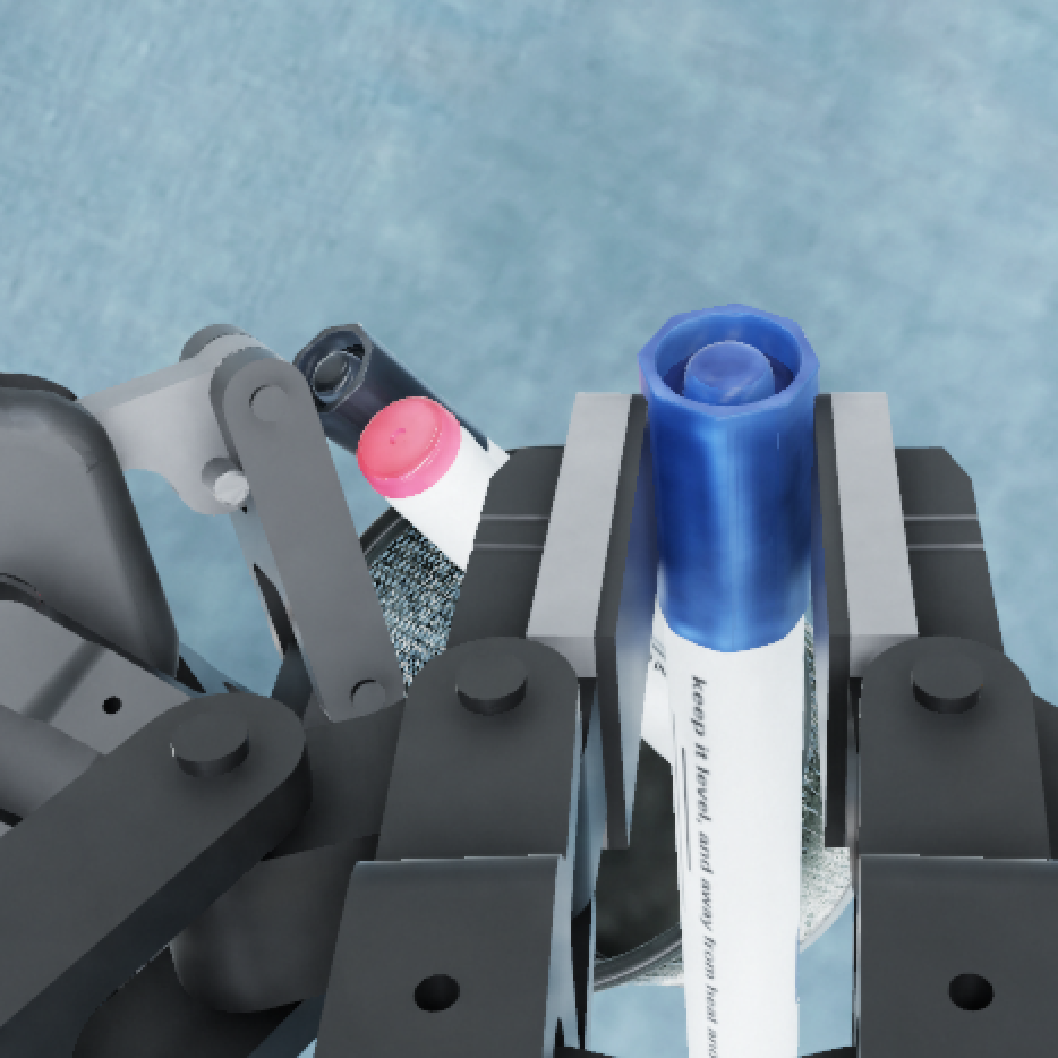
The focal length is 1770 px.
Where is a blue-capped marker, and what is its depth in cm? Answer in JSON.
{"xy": [723, 936], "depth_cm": 20.5}
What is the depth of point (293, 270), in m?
0.46
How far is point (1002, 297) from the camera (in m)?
0.45
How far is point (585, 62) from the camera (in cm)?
46.3
